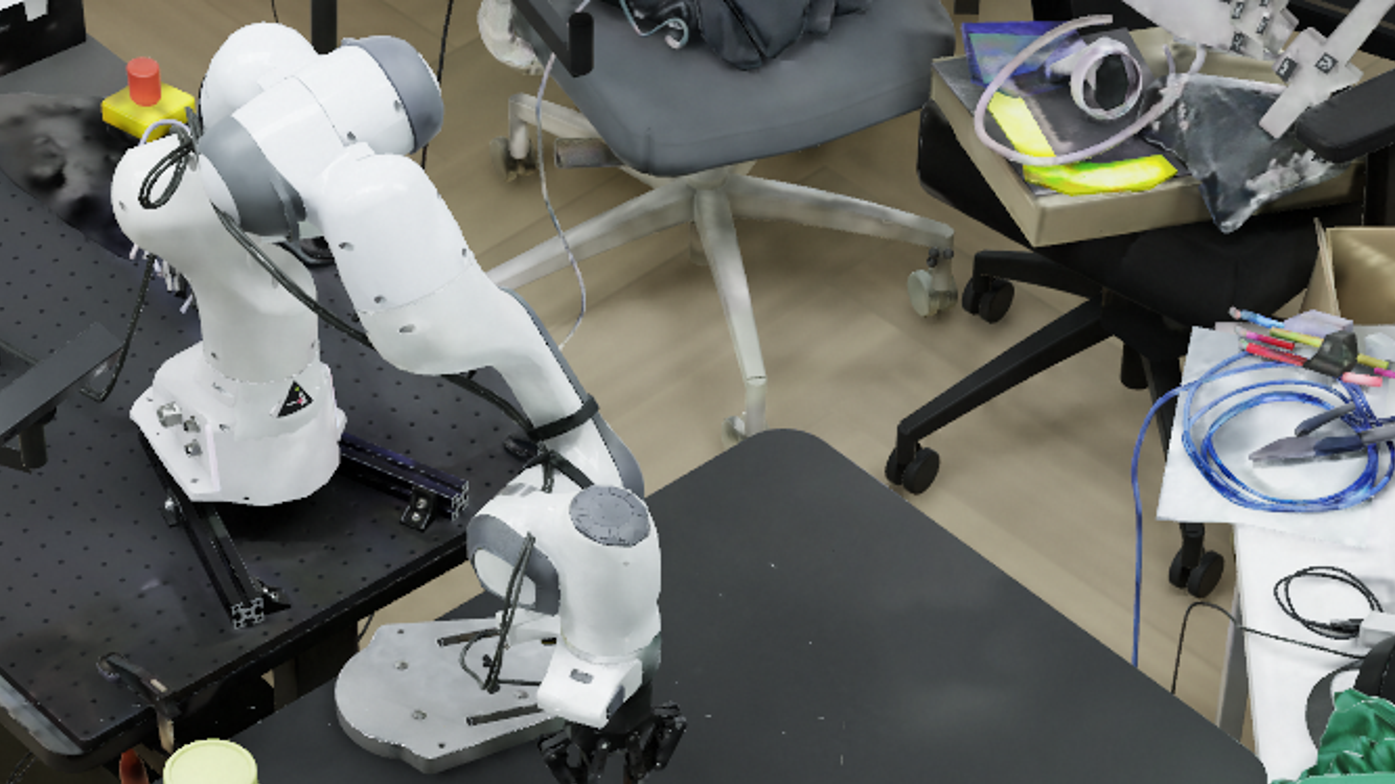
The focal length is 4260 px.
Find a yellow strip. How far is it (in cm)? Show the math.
Position in the image: (1090, 182)
Edge pixels: (1029, 182), (1177, 170)
Span in the image = sqrt((1177 - 1029)^2 + (182 - 170)^2) = 148 px
Actual span ≈ 17.4 cm
Depth = focal length * actual span / span in the image = 4260 * 17.4 / 148 = 500.8 cm
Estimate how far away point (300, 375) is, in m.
4.055
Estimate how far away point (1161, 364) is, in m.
5.279
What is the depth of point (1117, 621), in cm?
524.5
